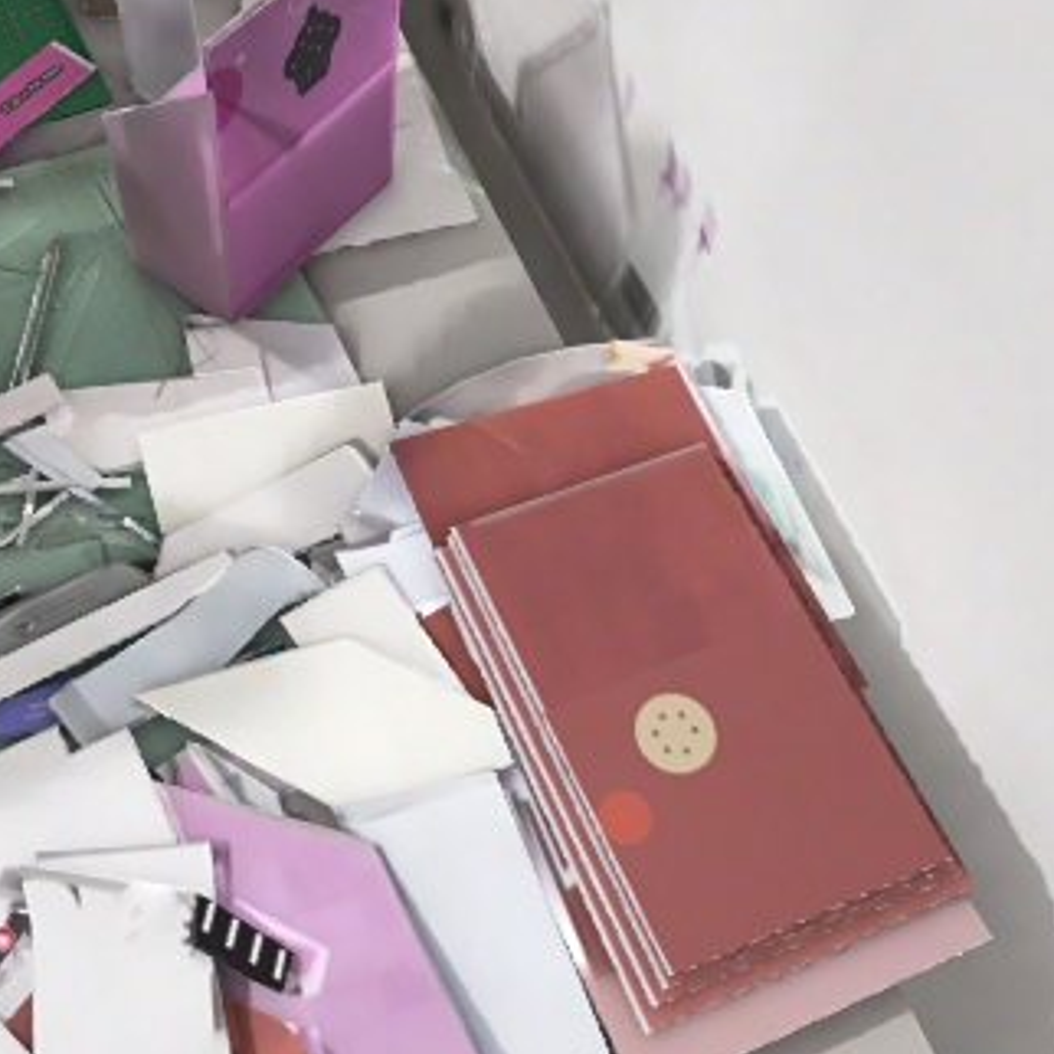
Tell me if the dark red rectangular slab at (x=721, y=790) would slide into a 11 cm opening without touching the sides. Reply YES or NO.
NO

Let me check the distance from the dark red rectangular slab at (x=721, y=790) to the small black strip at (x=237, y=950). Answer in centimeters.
That's roughly 30.3 cm.

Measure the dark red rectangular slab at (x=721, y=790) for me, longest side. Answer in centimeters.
My estimate is 32.0 cm.

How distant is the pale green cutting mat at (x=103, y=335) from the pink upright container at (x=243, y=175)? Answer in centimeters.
Best guess: 19.1 cm.

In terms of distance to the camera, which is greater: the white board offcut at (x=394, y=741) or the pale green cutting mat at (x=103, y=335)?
It would be the pale green cutting mat.

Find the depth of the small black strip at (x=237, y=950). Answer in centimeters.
93.8 cm.

